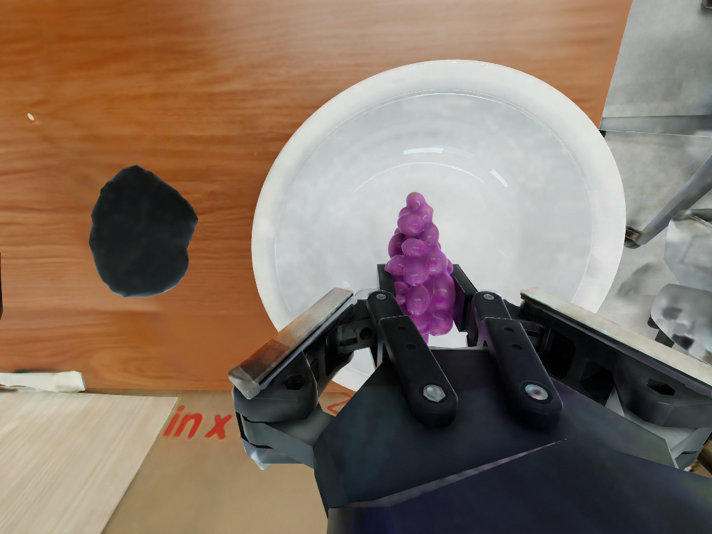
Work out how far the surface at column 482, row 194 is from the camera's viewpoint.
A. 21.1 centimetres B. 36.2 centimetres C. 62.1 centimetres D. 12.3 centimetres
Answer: A. 21.1 centimetres
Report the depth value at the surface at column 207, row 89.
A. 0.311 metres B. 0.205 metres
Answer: B. 0.205 metres
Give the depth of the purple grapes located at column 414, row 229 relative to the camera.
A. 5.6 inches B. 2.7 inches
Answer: A. 5.6 inches
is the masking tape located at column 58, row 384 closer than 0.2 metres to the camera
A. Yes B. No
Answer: B. No
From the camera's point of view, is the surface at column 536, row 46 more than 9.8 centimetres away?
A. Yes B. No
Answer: A. Yes
